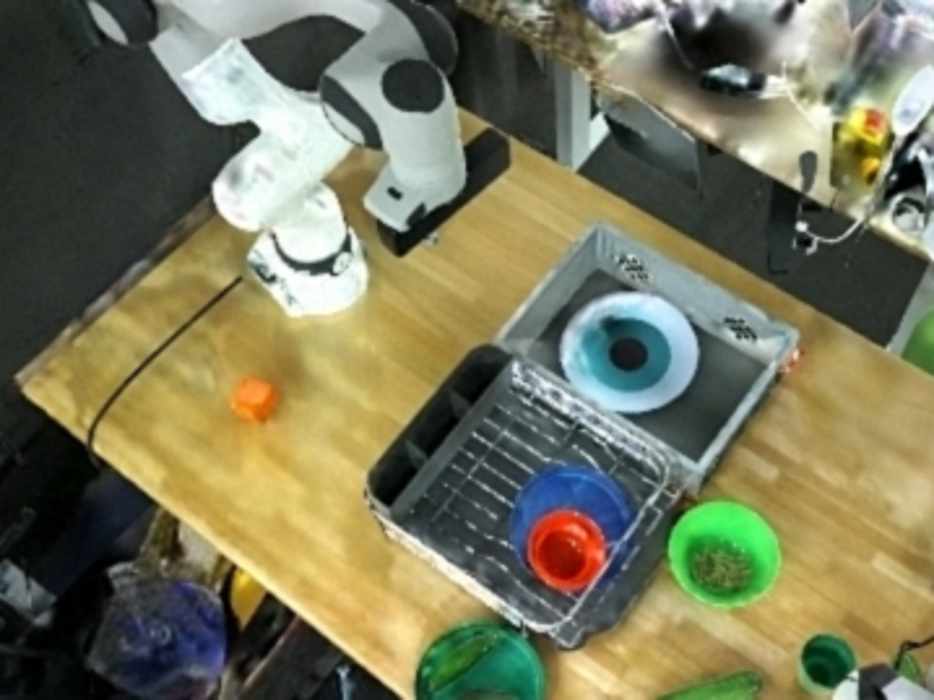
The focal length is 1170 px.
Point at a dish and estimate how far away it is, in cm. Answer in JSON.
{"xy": [641, 344], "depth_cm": 194.4}
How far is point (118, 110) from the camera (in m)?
1.871
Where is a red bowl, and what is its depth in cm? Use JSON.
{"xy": [568, 537], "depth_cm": 170.5}
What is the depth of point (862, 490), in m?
1.801
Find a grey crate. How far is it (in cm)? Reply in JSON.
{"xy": [695, 428], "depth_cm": 186.5}
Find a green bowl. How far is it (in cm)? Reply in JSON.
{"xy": [716, 534], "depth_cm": 176.9}
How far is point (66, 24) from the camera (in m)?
1.694
